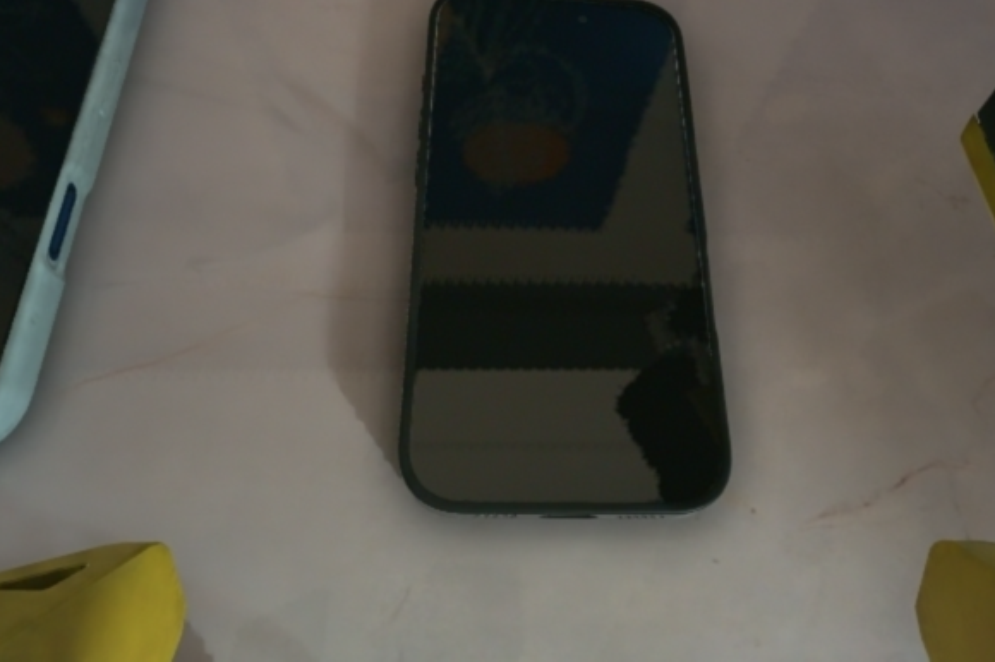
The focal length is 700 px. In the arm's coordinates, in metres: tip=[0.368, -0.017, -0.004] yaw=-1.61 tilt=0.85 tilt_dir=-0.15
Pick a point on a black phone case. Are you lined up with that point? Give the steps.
Black phone case: pixel (563, 508)
Spot straight below the gripper: (515, 586)
Error right in the picture: about 0.008 m
Error up in the picture: about 0.015 m
Picture right, in the arm's axes = (cos(yaw), sin(yaw)) = (cos(-1.61), sin(-1.61)) = (-0.039, -0.999)
Picture up, in the arm's axes = (-sin(yaw), cos(yaw)) = (0.999, -0.039)
Move = error right * picture right + error up * picture up = 0.008 * (-0.039, -0.999) + 0.015 * (0.999, -0.039) = (0.015, -0.009) m
Target = tip + move = (0.368, -0.017) + (0.015, -0.009) = (0.383, -0.026) m
Distance to move = sqrt(0.015^2 + (-0.009)^2) = 0.017 m
Lined up (within 0.02 m)? 0.017 < 0.02, so yes
